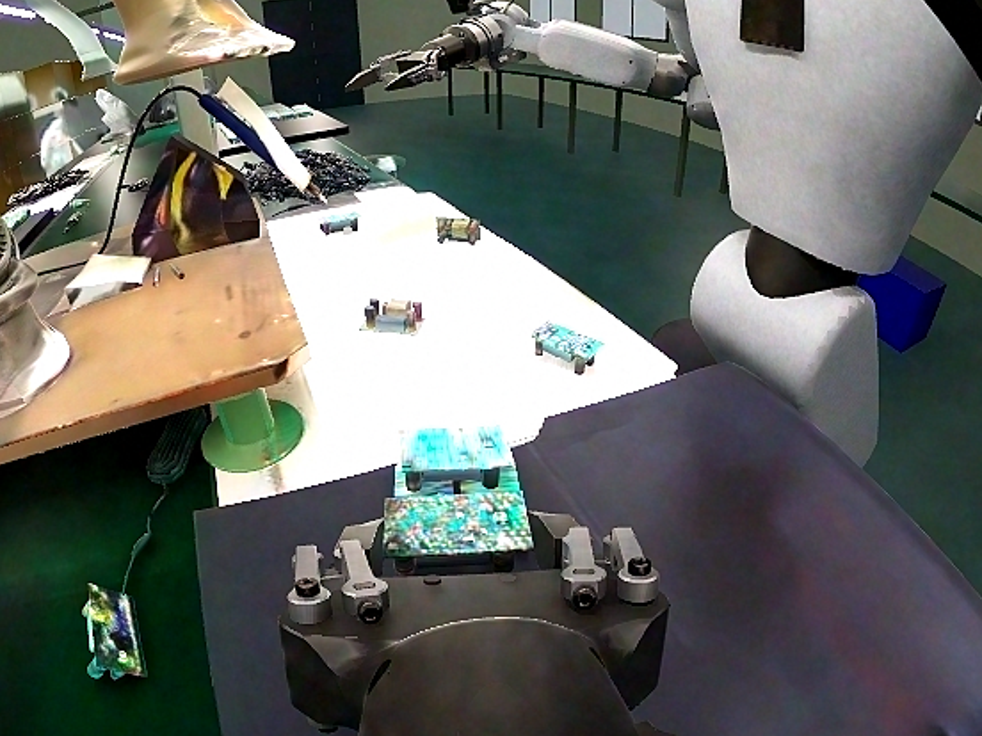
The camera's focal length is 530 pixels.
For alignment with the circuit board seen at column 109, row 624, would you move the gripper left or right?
left
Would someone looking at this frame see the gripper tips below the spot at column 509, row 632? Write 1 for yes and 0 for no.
0
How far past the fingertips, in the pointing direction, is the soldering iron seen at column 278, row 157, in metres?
0.287
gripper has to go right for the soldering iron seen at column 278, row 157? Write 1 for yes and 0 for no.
0
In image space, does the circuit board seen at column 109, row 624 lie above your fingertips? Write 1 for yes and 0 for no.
0
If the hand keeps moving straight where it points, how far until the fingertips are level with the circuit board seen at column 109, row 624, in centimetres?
1.9
